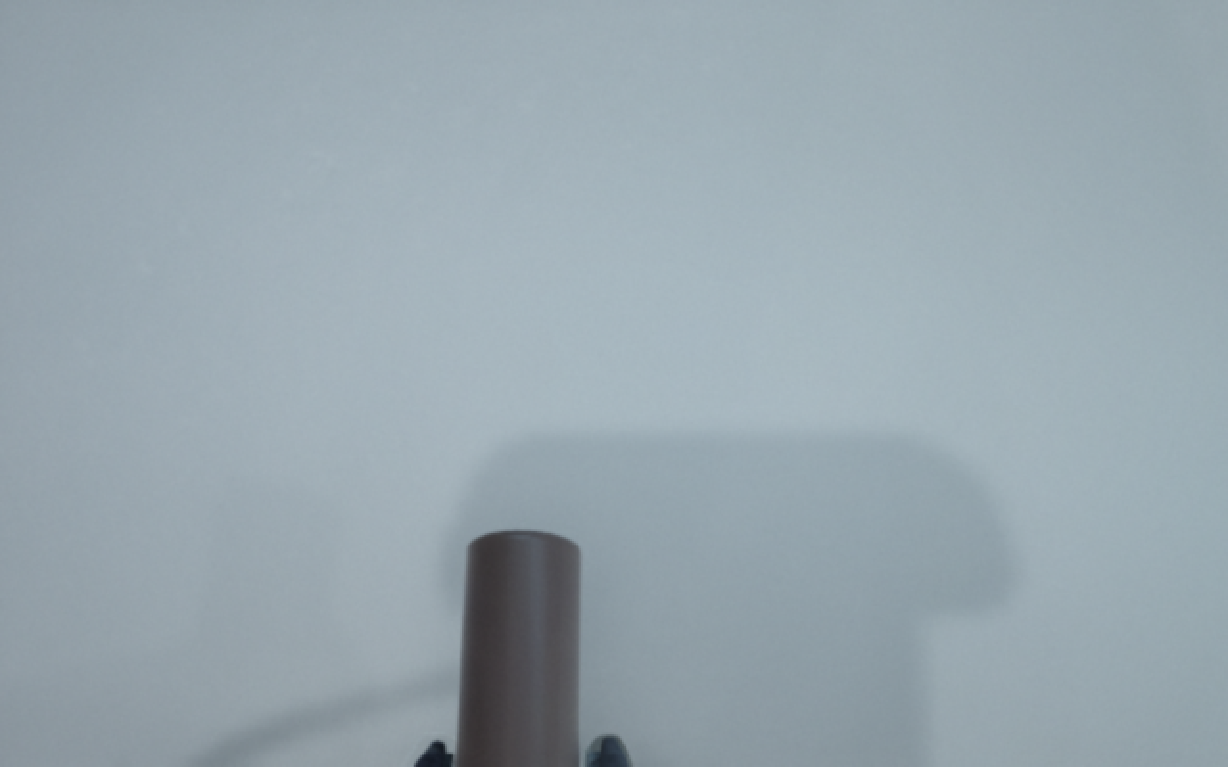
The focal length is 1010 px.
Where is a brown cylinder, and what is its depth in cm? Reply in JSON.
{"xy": [528, 629], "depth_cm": 9.4}
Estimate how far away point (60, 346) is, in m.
0.165
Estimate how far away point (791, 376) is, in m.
0.164
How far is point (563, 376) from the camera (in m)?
0.164
